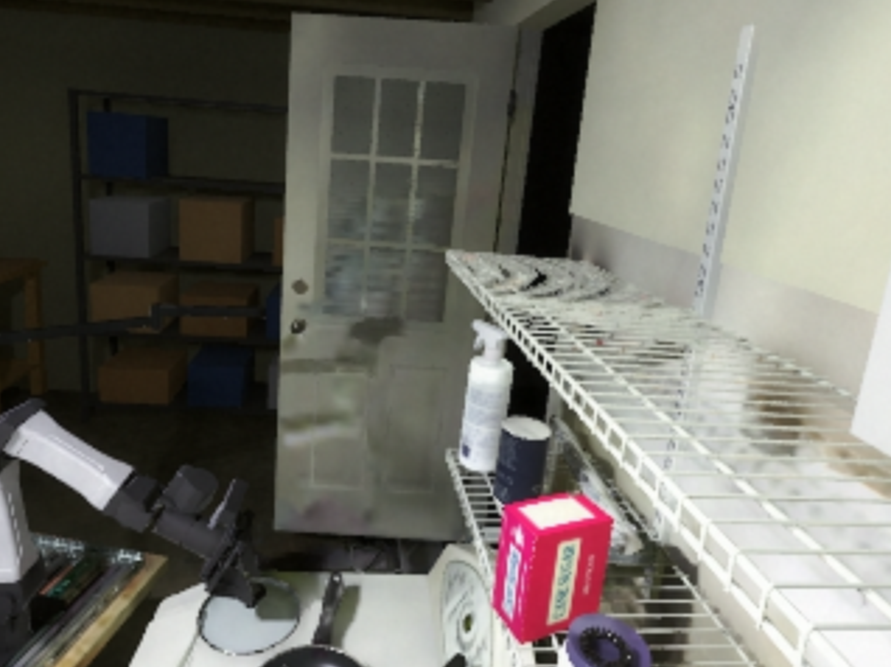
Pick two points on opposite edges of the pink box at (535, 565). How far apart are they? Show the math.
Actual span ≈ 13.9 cm
Opposite edges: (496, 560), (604, 574)
Apparent span = √((604 - 496)² + (574 - 560)²) = 109 px
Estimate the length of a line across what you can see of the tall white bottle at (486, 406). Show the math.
Actual span ≈ 20.9 cm
Opposite edges: (478, 470), (492, 362)
Apparent span = √((492 - 478)² + (470 - 362)²) = 109 px
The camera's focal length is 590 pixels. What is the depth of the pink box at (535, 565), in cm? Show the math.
Distance from the camera = focal length · actual span / apparent span = 590 · 13.9 / 109 = 75.2 cm
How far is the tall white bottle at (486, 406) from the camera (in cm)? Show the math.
Distance from the camera = focal length · actual span / apparent span = 590 · 20.9 / 109 = 113.1 cm
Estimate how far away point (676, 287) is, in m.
0.994
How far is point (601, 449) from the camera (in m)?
1.238
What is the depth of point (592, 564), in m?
0.746
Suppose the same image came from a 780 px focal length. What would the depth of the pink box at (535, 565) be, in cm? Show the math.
Distance from the camera = focal length · actual span / apparent span = 780 · 13.9 / 109 = 99.5 cm
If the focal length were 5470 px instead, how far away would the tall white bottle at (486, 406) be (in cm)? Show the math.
Distance from the camera = focal length · actual span / apparent span = 5470 · 20.9 / 109 = 1048.8 cm
